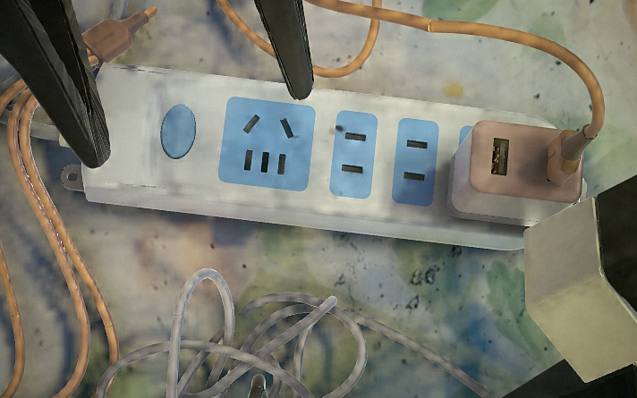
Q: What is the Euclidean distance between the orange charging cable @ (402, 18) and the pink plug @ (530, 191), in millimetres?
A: 89 mm
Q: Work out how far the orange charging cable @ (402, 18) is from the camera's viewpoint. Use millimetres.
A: 353 mm
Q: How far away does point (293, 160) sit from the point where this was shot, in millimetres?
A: 449 mm
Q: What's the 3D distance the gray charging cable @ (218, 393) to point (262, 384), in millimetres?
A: 163 mm
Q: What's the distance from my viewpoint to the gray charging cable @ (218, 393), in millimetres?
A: 447 mm
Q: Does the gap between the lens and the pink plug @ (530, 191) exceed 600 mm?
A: no
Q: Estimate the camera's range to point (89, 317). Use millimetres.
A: 458 mm
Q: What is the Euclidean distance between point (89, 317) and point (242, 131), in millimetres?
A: 94 mm
